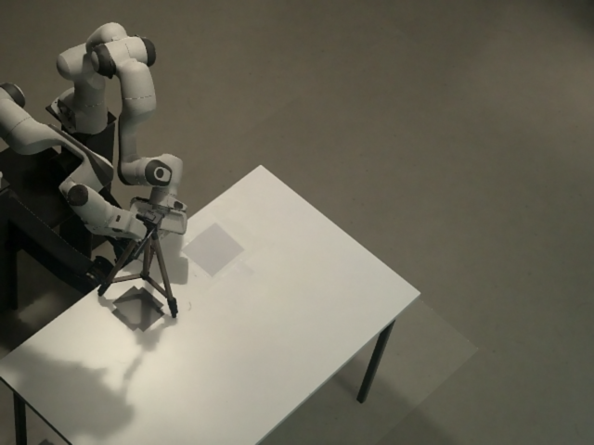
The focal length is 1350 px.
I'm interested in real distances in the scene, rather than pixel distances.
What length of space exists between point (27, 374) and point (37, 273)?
1174mm

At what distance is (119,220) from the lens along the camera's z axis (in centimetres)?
405.9

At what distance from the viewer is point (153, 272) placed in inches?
183.59

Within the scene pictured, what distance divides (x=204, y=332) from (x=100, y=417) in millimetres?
473

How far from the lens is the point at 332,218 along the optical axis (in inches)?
231.36

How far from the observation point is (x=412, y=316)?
562.4 cm

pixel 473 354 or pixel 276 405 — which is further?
pixel 473 354

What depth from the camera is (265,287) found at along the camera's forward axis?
4.69 m

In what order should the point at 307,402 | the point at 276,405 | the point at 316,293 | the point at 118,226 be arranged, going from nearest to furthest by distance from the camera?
the point at 118,226 < the point at 276,405 < the point at 316,293 < the point at 307,402

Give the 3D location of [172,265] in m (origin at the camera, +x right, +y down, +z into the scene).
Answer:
(-0.433, 0.150, 4.691)

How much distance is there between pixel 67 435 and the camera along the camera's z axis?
4240 millimetres

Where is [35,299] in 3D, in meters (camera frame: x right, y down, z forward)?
(-1.042, 0.309, 5.400)

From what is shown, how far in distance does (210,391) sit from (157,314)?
340 mm

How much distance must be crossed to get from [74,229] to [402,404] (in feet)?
4.88

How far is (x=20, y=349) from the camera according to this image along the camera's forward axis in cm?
440.0

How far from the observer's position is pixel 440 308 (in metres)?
5.67

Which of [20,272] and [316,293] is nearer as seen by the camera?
[316,293]
